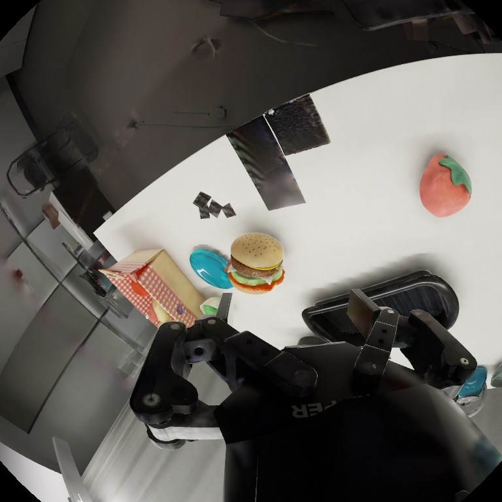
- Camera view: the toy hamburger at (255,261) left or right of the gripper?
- It's left for the toy hamburger at (255,261).
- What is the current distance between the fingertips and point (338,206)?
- It's 12.4 cm.
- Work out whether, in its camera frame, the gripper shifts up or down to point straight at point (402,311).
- Shift down.
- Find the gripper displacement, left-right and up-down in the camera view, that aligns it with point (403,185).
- Jog 12.1 cm to the right and 9.4 cm up.
